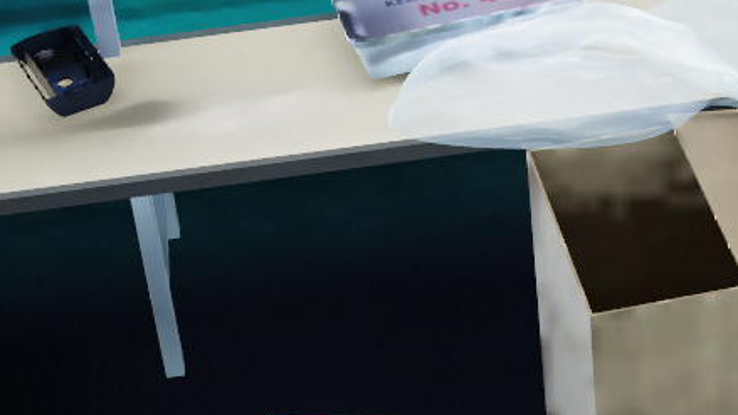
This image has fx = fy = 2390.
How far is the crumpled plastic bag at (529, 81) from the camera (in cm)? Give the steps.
Actual span: about 53.5 cm
Edge pixels: (398, 94), (724, 62)
Span in the image = sqrt((724 - 398)^2 + (94 - 62)^2) = 328 px
Distance = focal length * actual span / span in the image = 2390 * 53.5 / 328 = 389.8 cm
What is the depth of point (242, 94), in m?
4.012
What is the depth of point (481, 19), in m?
3.949
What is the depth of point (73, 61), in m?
4.138
